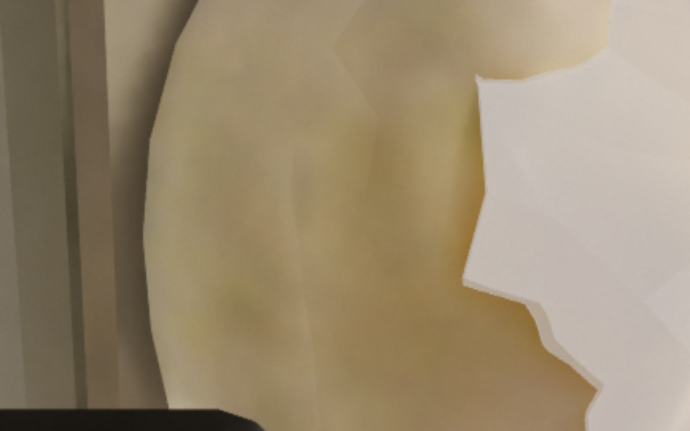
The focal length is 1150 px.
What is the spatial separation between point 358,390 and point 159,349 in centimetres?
2.7

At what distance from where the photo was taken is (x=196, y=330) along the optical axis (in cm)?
11.6

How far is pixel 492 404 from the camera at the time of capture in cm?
10.8

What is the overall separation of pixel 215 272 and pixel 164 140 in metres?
0.01

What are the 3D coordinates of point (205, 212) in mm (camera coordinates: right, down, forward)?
(-13, 0, 112)

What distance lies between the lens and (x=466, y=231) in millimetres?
107

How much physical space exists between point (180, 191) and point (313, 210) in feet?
0.05

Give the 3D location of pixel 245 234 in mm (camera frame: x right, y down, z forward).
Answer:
(-9, 2, 109)

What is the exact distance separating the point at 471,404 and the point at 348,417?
1.2 centimetres

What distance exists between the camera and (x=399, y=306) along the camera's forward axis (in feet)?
0.35

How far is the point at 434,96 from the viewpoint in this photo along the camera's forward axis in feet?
0.35

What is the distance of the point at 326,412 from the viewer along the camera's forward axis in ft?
0.36

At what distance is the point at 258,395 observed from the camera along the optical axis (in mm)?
112

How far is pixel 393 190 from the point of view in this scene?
0.11 m

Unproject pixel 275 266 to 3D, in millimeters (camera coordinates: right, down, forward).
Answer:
(-6, 5, 108)

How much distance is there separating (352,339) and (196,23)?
0.04 m

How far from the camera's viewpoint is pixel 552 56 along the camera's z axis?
0.11m
